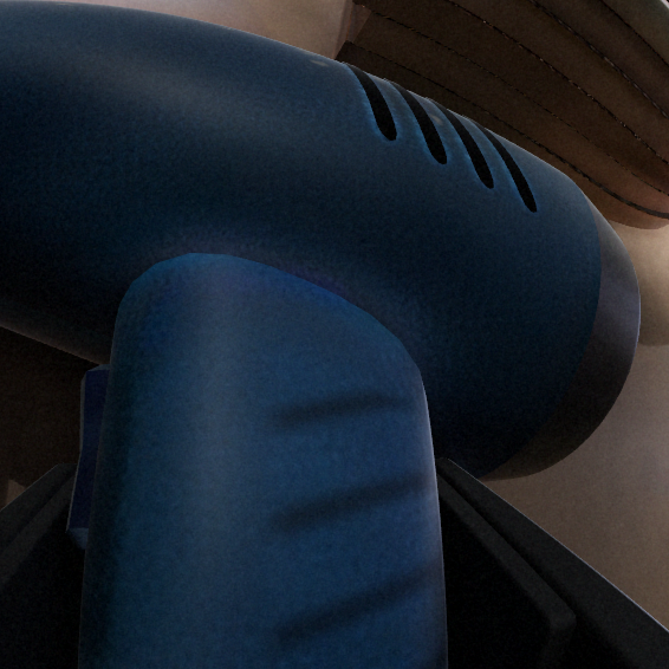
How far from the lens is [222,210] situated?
0.185 ft

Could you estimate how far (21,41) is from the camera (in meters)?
0.053

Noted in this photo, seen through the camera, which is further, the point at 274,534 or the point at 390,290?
the point at 390,290

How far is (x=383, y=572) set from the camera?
0.141 ft

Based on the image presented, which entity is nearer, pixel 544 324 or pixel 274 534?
pixel 274 534

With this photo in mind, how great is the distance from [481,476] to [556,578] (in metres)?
0.043

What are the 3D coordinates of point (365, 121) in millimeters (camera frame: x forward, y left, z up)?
(63, -5, 30)

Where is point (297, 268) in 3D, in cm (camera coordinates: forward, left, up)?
(5.9, 0.4, 0.8)

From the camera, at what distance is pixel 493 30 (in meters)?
0.155

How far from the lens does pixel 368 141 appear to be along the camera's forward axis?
0.203ft

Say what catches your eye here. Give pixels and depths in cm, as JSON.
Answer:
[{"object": "rounded shelf board", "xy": [487, 92], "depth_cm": 18.6}, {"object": "blue heat gun", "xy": [203, 222], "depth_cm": 5.6}]

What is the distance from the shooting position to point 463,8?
0.495ft

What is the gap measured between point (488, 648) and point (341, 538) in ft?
0.067

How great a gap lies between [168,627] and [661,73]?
0.246 m

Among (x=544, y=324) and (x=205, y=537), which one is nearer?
(x=205, y=537)

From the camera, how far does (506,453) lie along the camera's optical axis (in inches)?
2.88

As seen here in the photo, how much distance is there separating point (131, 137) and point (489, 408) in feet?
0.202

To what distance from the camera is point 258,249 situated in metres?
0.058
